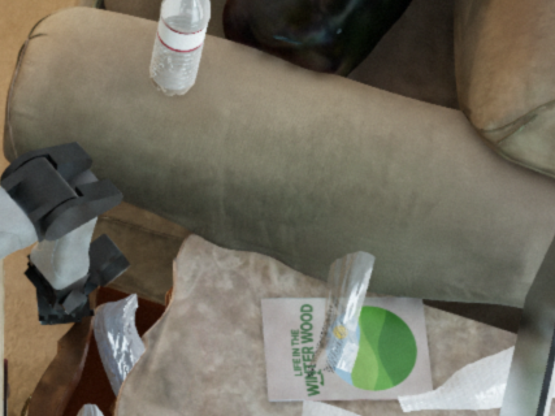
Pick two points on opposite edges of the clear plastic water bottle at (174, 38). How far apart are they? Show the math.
Physical size ≈ 6.3 cm
Edges: (156, 34), (202, 45)
Size in pixels = sqrt((202 - 156)^2 + (45 - 34)^2) = 47 px
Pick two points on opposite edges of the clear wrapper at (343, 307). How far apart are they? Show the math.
Physical size ≈ 16.5 cm
Edges: (330, 369), (356, 252)
Size in pixels = sqrt((356 - 330)^2 + (369 - 252)^2) = 120 px
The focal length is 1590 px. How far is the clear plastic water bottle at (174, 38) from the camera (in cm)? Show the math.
Distance = focal length * physical size / size in pixels = 1590 * 6.3 / 47 = 213.1 cm
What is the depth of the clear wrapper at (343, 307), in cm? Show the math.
Distance = focal length * physical size / size in pixels = 1590 * 16.5 / 120 = 218.6 cm
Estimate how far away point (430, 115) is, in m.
2.208
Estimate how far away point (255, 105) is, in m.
2.178
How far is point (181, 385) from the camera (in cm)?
216.6
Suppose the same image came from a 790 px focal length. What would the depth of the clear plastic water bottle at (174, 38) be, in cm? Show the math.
Distance = focal length * physical size / size in pixels = 790 * 6.3 / 47 = 105.9 cm
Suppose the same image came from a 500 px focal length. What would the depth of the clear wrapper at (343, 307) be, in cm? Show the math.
Distance = focal length * physical size / size in pixels = 500 * 16.5 / 120 = 68.8 cm
